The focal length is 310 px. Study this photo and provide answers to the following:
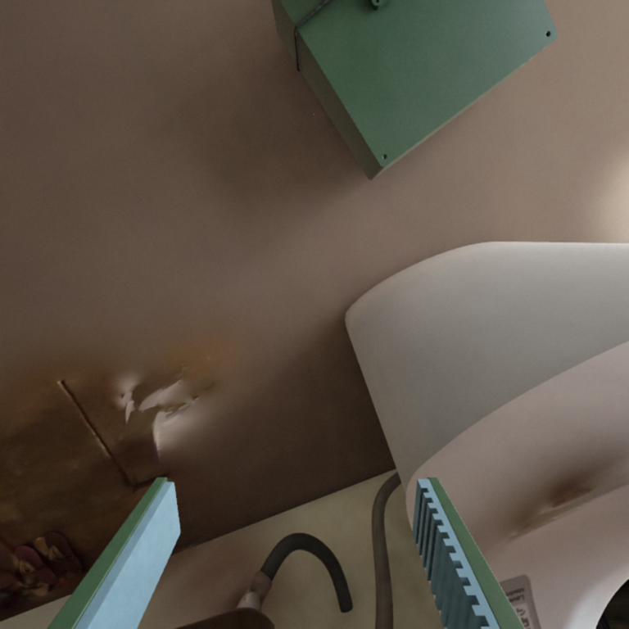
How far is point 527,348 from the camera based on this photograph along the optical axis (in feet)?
1.25

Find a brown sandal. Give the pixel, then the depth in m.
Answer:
(54, 537), 1.404 m

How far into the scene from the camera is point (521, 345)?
0.39 m

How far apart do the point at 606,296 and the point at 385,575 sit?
0.73 meters

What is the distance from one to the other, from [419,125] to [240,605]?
4.156ft

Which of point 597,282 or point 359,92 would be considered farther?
point 359,92

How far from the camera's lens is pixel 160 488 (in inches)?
4.06

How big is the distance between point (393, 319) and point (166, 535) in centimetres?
66.9

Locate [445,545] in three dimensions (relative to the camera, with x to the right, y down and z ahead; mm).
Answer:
(36, 63, 84)

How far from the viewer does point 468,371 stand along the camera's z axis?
16.08 inches

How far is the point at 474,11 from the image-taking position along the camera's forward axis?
0.73m

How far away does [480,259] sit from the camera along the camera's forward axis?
0.80 meters

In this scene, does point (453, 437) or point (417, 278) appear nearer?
point (453, 437)

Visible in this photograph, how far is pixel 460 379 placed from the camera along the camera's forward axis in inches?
15.96

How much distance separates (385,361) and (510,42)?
84.3cm

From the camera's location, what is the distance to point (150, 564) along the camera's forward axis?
91mm

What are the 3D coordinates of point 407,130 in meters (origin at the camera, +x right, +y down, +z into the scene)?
(0.241, -0.477, 0.794)

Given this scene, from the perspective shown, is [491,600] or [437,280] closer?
[491,600]
